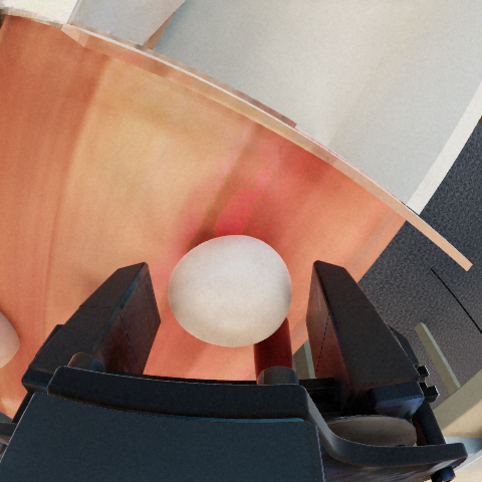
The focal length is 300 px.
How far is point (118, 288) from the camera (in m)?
0.075
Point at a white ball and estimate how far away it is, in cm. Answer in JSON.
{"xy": [254, 303], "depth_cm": 8.4}
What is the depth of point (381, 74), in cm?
17.7
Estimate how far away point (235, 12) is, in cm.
17.4
